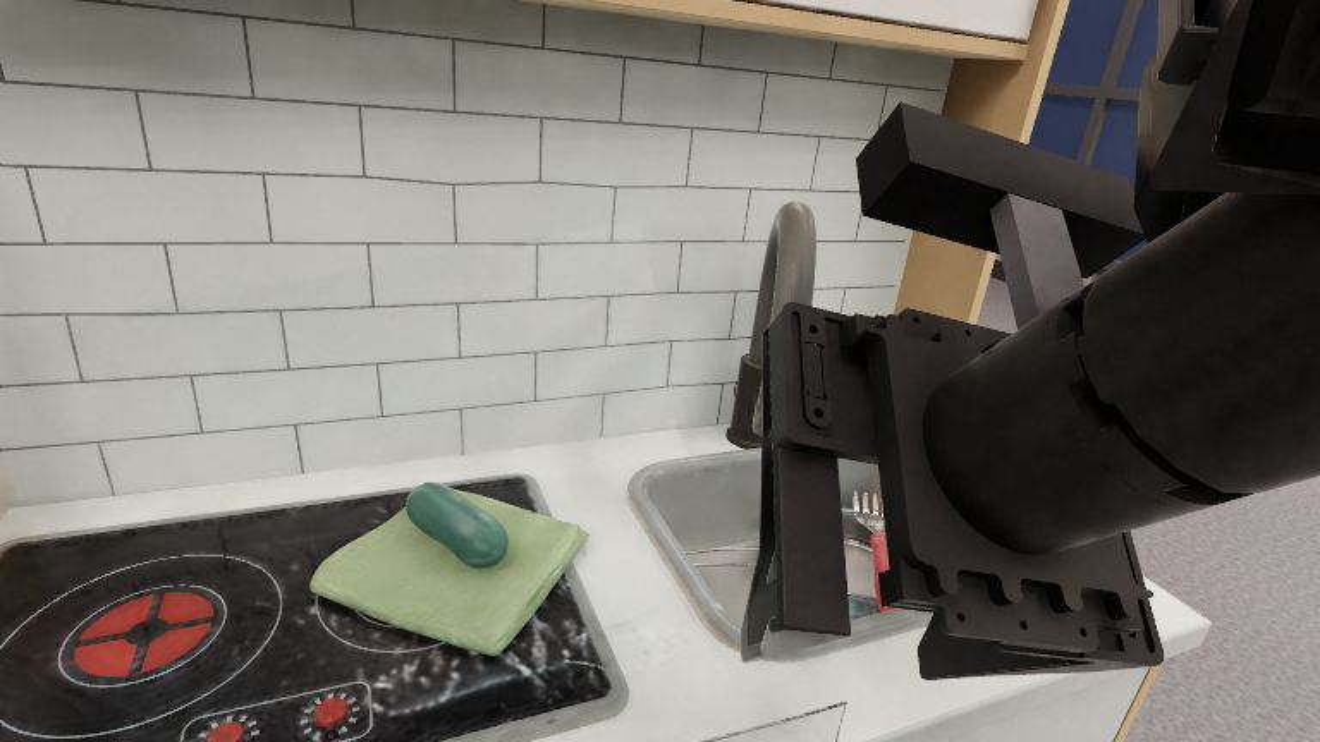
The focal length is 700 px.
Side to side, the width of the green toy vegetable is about 1.0 in.
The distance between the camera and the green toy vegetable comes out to 13.6 in.
